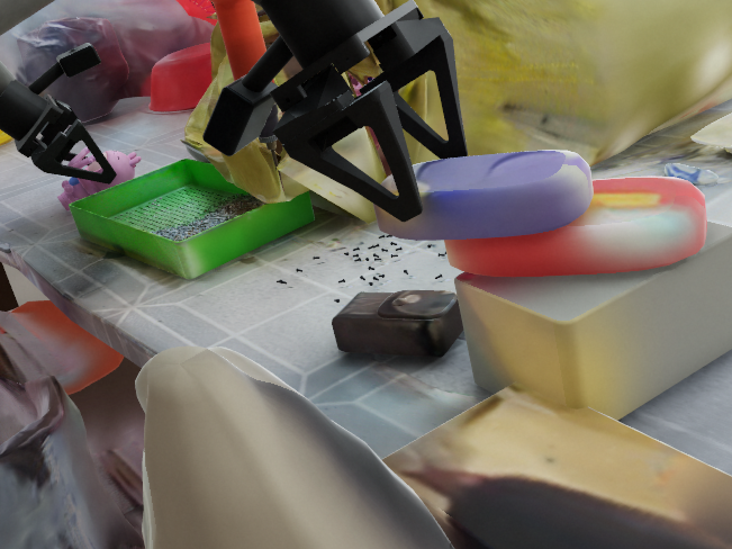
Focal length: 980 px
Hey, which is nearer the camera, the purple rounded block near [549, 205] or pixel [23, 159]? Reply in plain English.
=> The closer one is the purple rounded block near [549, 205].
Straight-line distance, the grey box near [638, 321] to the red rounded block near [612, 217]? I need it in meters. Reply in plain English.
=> 0.059 m or so.
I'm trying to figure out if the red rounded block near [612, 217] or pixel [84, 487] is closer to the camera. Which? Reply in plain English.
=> That's the red rounded block near [612, 217].
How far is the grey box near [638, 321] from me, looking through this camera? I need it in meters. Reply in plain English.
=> Roughly 0.526 m.
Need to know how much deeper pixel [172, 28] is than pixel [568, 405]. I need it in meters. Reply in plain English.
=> About 1.296 m.
